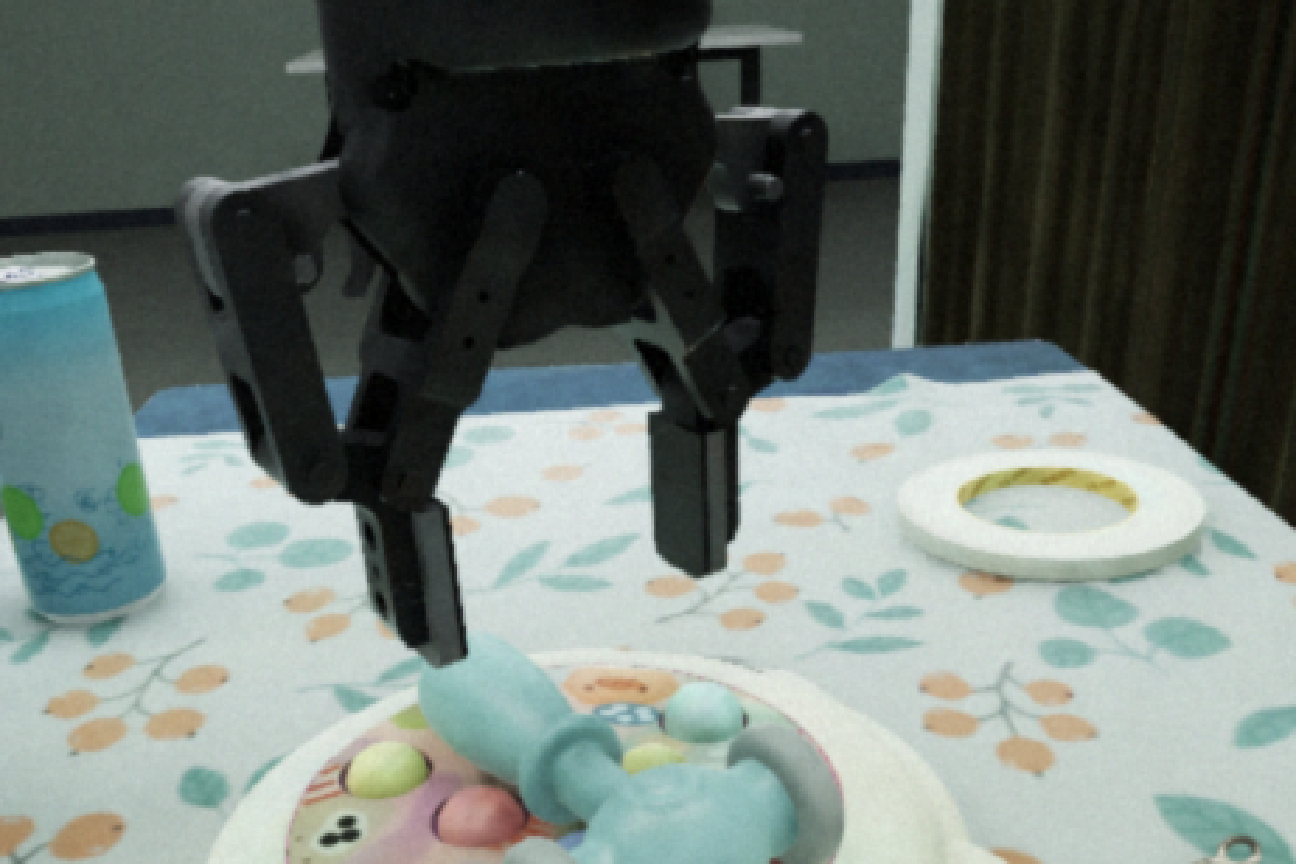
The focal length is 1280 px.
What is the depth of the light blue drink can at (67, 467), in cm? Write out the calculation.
Physical span ≈ 14.9 cm
Edges: (15, 258), (105, 619)
Apparent span = √((105 − 15)² + (619 − 258)²) = 372 px
Depth = focal length × physical span ÷ apparent span = 1280 × 14.9 ÷ 372 = 51.3 cm
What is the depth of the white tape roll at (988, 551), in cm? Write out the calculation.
Physical span ≈ 13.1 cm
Edges: (895, 514), (1203, 514)
Apparent span = 1203 − 895 = 308 px
Depth = focal length × physical span ÷ apparent span = 1280 × 13.1 ÷ 308 = 54.4 cm
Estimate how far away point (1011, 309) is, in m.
1.061
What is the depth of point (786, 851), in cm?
28.6
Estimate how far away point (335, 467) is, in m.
0.242
